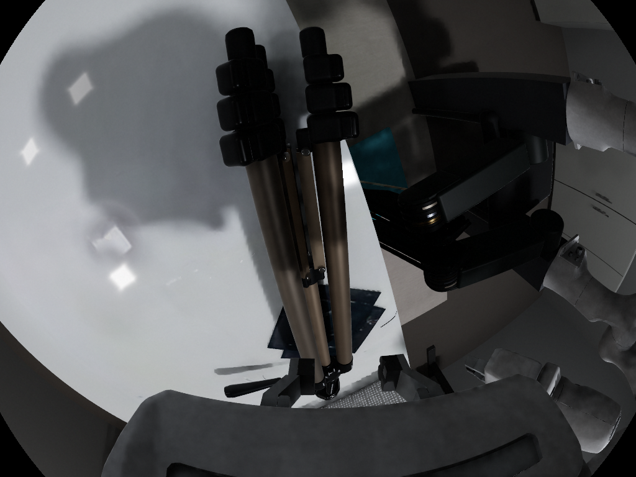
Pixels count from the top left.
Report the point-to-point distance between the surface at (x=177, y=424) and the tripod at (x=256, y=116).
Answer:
~0.152 m
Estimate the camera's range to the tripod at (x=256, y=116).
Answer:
~0.120 m
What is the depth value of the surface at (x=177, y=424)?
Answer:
~0.071 m
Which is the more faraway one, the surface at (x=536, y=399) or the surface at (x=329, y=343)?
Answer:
the surface at (x=329, y=343)
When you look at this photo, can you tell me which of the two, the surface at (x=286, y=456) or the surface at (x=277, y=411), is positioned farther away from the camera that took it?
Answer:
the surface at (x=277, y=411)
